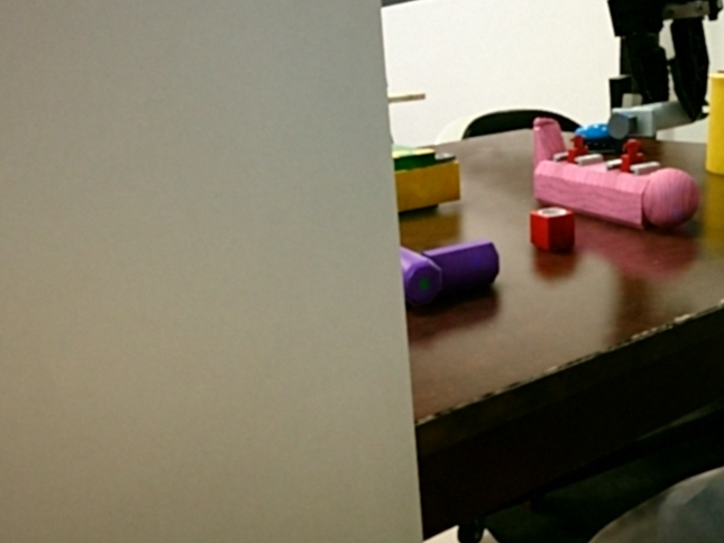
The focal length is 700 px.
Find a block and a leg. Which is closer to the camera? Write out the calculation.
Block: pixel (543, 222), depth: about 52.1 cm
Leg: pixel (617, 201), depth: about 57.4 cm
Comparison: 52.1 < 57.4
Answer: block
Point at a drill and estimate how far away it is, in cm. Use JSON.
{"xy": [432, 281], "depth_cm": 43.2}
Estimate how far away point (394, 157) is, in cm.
66.1
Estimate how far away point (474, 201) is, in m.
0.712
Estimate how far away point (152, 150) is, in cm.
19.0
